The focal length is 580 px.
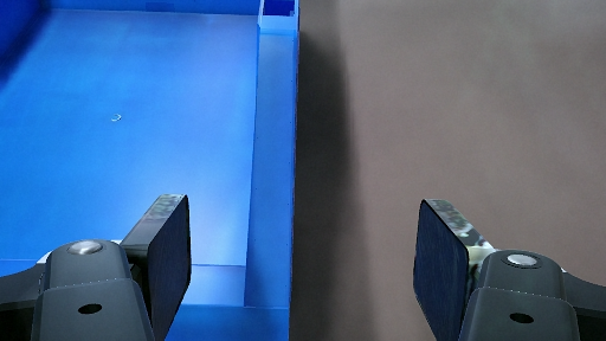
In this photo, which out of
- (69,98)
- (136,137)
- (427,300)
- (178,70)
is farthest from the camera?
(178,70)

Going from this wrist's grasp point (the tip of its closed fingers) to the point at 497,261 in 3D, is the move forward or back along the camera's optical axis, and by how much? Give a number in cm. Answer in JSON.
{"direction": "back", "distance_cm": 5.0}

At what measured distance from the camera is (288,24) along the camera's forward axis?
0.609ft

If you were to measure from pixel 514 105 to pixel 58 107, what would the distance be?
0.33m

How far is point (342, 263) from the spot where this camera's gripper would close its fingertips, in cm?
17.6

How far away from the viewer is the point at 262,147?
0.605 feet

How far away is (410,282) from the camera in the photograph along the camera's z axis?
0.30m

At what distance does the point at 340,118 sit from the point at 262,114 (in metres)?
0.23

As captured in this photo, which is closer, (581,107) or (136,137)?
(136,137)

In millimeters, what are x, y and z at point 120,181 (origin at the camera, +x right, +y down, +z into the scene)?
(-109, 7, 345)

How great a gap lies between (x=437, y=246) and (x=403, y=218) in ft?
0.73

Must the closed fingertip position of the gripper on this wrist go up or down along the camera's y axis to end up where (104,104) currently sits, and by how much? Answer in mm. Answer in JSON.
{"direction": "up", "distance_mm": 60}

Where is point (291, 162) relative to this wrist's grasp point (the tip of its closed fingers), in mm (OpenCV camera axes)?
(-2, -16, 45)

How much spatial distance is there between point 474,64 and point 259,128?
33.5 cm

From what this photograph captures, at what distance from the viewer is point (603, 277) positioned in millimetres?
309

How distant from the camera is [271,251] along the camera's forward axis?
188mm

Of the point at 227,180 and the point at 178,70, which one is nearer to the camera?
the point at 227,180

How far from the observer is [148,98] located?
0.41 meters

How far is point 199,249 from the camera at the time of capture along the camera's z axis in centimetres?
30.7

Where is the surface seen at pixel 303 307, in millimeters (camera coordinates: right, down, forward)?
(0, 68, 288)

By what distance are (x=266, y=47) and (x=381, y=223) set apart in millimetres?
177

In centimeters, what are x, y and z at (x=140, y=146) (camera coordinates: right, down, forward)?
(-10.4, -1.6, 37.0)

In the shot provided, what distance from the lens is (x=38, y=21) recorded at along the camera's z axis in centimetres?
49.1

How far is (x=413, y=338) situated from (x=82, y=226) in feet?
0.61

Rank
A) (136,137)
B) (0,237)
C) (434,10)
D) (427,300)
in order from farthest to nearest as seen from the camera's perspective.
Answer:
(434,10) > (136,137) > (0,237) > (427,300)

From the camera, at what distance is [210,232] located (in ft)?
1.04

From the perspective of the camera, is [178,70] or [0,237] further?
[178,70]
